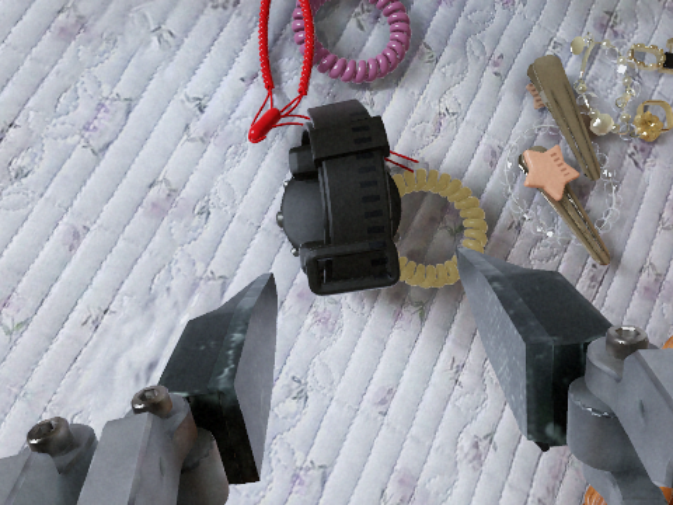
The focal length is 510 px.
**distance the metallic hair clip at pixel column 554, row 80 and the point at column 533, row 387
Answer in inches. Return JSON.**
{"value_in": 7.8}

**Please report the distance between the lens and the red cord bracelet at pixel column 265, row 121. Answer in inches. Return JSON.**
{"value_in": 8.3}

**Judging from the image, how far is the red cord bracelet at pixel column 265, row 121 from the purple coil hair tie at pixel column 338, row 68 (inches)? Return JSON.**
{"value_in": 1.7}

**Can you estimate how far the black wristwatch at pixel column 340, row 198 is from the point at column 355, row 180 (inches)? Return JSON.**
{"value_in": 0.3}

